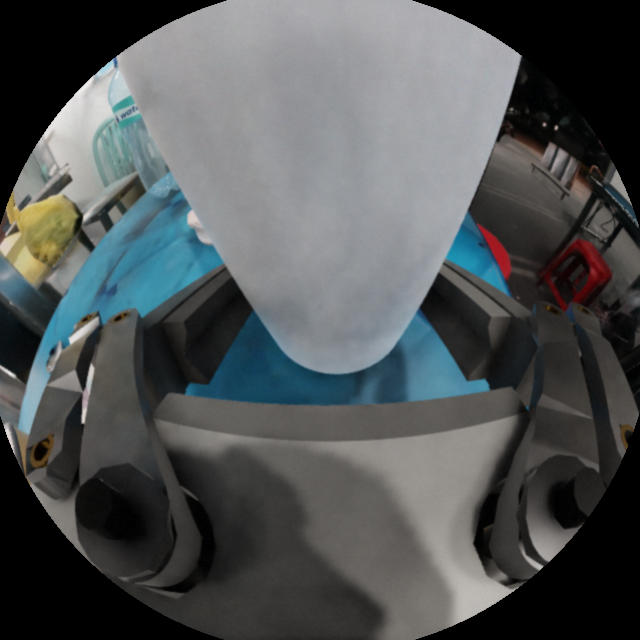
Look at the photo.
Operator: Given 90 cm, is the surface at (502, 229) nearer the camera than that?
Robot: Nope
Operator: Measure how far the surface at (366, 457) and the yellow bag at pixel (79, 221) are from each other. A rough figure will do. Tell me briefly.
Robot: Close to 61 cm.
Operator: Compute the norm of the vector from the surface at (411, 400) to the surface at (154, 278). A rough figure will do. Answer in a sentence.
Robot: It's about 23 cm.
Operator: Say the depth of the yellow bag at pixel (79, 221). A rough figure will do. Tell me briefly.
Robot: About 26 cm from the camera.
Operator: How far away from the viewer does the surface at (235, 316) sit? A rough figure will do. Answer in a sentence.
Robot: That's 8 cm.
